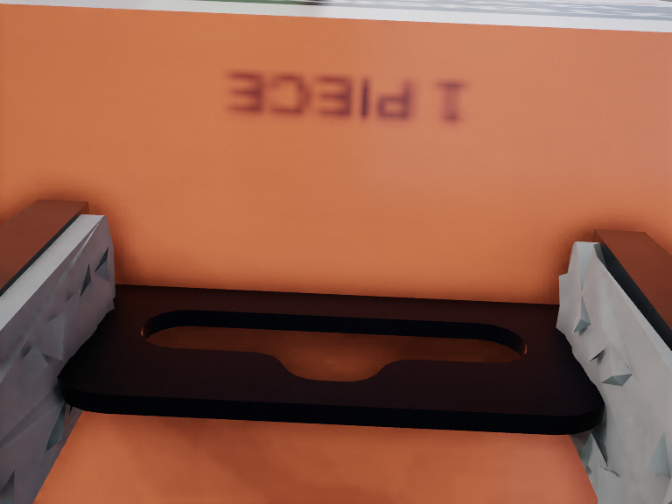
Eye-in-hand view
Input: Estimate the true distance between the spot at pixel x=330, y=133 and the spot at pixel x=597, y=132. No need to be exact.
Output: 2 centimeters
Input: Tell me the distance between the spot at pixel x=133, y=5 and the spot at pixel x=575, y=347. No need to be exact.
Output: 5 centimeters
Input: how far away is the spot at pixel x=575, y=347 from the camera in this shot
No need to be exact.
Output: 6 centimeters
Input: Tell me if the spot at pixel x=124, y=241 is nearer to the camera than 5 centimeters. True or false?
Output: false
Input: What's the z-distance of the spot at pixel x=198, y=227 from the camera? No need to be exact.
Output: 7 centimeters
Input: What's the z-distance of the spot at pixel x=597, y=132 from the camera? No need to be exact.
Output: 7 centimeters
